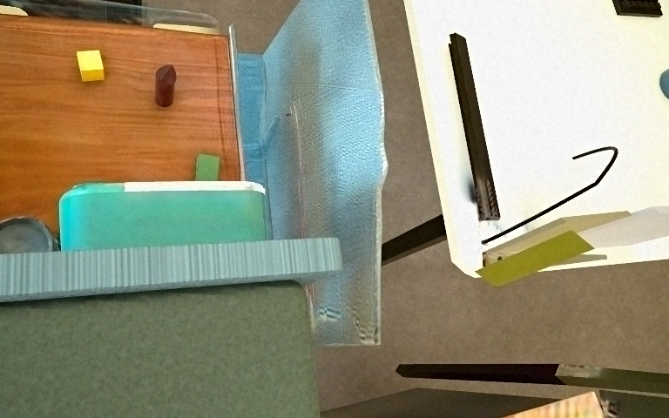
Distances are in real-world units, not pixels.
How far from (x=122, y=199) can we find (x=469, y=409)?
819 mm

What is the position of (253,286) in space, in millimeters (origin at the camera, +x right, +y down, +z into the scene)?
(-68, 65, 436)

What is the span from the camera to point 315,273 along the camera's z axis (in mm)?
442

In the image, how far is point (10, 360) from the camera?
359mm

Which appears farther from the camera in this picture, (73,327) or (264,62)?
(264,62)

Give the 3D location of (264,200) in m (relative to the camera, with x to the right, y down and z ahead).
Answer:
(-0.085, -0.010, 0.629)

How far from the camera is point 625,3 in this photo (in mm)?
1112

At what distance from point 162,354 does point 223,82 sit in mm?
511

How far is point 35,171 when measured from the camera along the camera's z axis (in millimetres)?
676

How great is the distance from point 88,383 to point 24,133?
1.474 ft

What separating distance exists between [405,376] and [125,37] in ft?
3.735

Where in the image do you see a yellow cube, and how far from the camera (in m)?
[91,61], 0.709 m

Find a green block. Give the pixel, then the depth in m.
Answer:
[205,161], 0.725 m

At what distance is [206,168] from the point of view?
0.723 metres

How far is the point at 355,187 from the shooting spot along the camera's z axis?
30.33 inches

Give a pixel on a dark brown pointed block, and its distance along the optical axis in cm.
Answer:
[164,75], 68.8 cm

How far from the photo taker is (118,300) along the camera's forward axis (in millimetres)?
396

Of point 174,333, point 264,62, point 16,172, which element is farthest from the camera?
point 264,62

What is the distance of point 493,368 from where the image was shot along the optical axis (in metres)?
1.090

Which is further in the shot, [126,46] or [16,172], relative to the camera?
[126,46]
